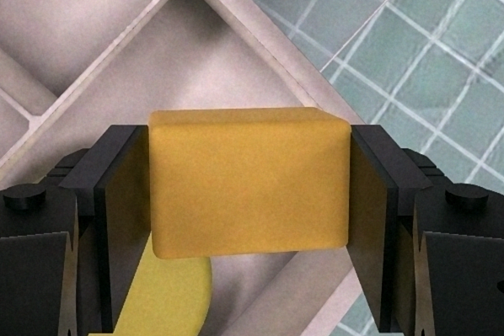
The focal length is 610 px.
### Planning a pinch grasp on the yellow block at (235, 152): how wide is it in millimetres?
Around 35 millimetres across.

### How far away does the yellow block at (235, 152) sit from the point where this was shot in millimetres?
The camera is 104 millimetres from the yellow block at (235, 152).

